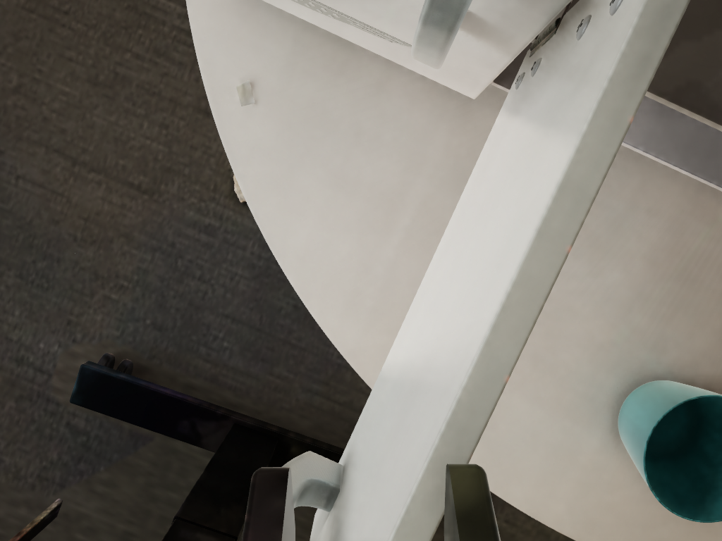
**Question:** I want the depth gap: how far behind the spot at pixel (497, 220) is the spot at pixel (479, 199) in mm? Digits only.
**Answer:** 59

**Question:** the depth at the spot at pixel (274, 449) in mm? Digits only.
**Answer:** 1164

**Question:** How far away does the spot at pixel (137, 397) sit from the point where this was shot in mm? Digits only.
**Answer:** 1192

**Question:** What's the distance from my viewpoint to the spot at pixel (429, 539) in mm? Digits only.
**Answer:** 170

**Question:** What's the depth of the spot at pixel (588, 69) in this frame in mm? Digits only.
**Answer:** 183

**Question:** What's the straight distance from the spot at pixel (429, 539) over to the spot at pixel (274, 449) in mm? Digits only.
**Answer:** 1028

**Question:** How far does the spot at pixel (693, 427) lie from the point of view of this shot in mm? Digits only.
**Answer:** 523

